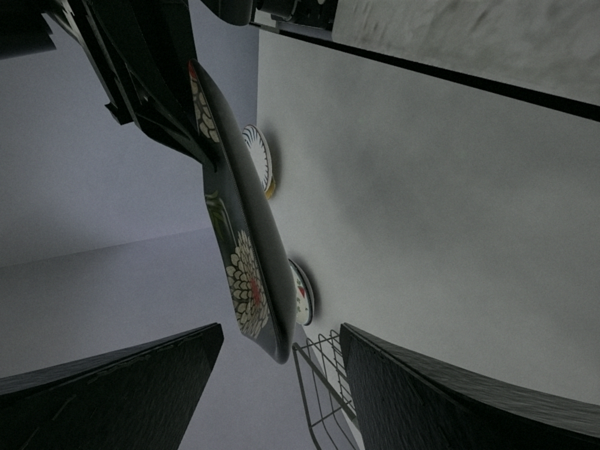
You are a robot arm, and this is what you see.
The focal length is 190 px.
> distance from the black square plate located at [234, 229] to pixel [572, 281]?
around 30.5 cm
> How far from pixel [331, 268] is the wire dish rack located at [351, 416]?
around 23.2 cm
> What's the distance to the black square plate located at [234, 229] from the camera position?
around 24.2 cm
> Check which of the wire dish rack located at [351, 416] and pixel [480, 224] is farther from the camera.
the wire dish rack located at [351, 416]
